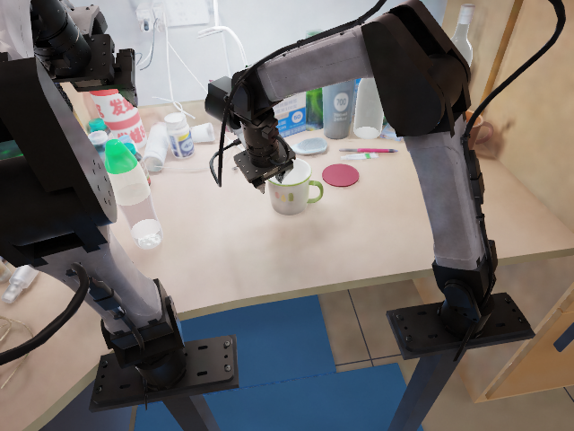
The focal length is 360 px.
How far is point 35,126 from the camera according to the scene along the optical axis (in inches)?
8.28

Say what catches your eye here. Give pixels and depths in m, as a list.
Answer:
- pill bottle [179,145]: 0.934 m
- red coaster [347,171]: 0.890 m

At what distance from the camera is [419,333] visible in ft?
1.849

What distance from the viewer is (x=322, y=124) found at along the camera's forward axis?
1045 millimetres

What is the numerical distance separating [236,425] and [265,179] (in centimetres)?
87.7

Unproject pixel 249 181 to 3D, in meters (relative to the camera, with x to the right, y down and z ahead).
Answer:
(-0.067, -0.061, 0.661)

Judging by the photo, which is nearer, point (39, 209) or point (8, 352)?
point (8, 352)

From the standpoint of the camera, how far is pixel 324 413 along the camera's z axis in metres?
1.165

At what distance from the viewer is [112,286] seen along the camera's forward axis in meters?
0.351

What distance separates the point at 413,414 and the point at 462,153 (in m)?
0.649

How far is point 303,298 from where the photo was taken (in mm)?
1482

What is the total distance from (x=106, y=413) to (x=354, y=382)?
0.762 metres

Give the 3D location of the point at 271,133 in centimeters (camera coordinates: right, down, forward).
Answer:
(-2.5, -12.9, 57.5)

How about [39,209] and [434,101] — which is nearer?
[39,209]

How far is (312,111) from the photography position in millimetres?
1016

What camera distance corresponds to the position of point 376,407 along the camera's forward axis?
117.3cm

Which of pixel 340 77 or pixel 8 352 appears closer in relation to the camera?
pixel 8 352

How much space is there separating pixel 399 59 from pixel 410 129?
0.241ft
